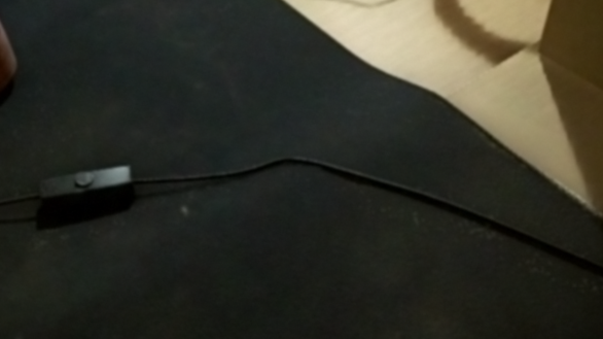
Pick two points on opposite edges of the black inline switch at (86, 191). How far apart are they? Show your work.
Real span ≈ 2.2 cm
Opposite edges: (83, 172), (89, 206)
Span in the image = √((89 − 83)² + (206 − 172)²) = 35 px
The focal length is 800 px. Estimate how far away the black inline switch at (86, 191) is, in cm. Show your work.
Depth = focal length × real span / span in the image = 800 × 2.2 / 35 = 50.3 cm
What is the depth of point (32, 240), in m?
0.49
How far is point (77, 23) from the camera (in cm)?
66.3
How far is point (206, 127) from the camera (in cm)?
55.8
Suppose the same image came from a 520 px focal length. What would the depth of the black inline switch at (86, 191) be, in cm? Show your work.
Depth = focal length × real span / span in the image = 520 × 2.2 / 35 = 32.7 cm
